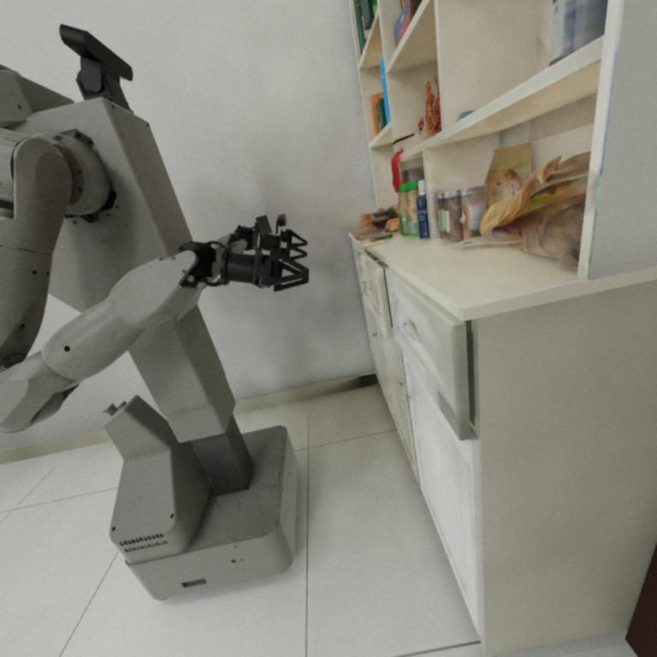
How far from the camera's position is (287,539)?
981 mm

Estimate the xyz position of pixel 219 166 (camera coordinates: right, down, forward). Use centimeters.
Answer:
(-51.7, -76.8, 141.3)

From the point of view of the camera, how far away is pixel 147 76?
1.273m

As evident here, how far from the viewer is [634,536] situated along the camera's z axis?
598mm

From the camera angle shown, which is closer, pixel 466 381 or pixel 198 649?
pixel 466 381

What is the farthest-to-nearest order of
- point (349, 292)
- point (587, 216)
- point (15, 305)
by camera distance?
point (349, 292), point (15, 305), point (587, 216)

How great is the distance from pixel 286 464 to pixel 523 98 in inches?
48.18

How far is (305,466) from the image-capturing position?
56.01 inches

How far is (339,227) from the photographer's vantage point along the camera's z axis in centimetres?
154.7

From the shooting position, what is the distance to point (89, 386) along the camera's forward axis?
1.816 meters

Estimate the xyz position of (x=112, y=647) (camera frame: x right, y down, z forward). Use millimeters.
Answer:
(-676, 997, 934)

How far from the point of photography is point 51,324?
1.659 m

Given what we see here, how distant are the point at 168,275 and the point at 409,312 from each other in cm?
47.8

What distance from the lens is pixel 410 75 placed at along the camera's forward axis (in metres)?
0.957

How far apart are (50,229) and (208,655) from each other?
118.8cm

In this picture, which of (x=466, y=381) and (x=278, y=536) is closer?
(x=466, y=381)

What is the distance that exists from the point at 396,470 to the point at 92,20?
223.3cm
